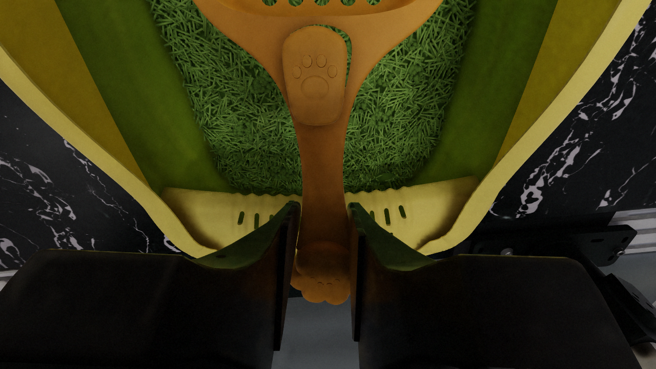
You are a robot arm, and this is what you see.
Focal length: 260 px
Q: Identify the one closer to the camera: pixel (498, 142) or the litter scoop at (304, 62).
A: the litter scoop at (304, 62)
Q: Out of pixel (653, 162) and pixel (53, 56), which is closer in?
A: pixel (53, 56)
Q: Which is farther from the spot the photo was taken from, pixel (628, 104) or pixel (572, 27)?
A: pixel (628, 104)
